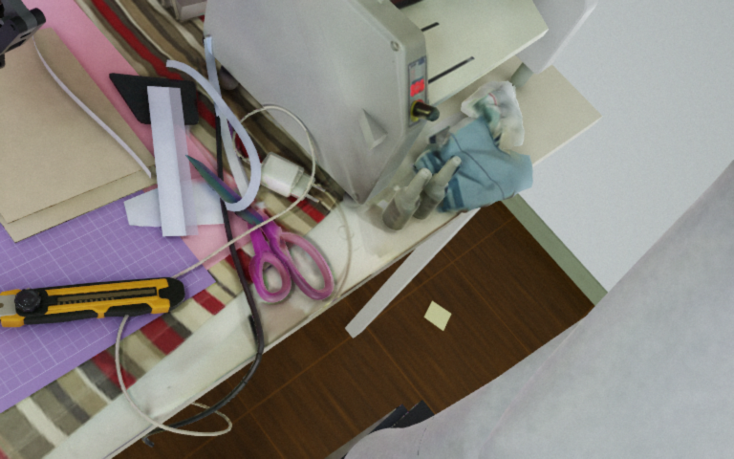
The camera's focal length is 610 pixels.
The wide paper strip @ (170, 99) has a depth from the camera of 69.9 cm.
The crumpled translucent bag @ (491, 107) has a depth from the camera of 88.4 cm.
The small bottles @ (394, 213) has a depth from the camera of 73.7 cm.
